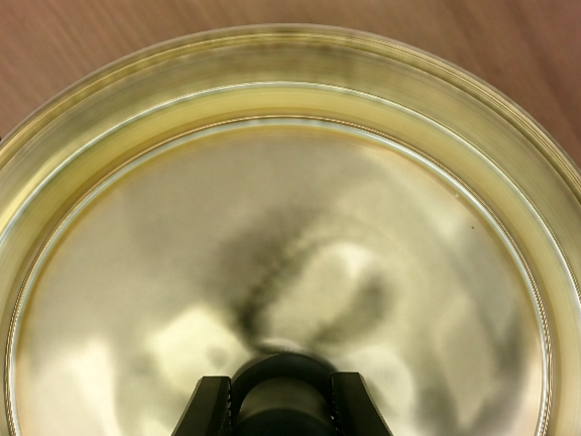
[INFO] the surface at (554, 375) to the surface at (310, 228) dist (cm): 7.2
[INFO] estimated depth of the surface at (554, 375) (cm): 13.0
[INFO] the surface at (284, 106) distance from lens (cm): 11.8
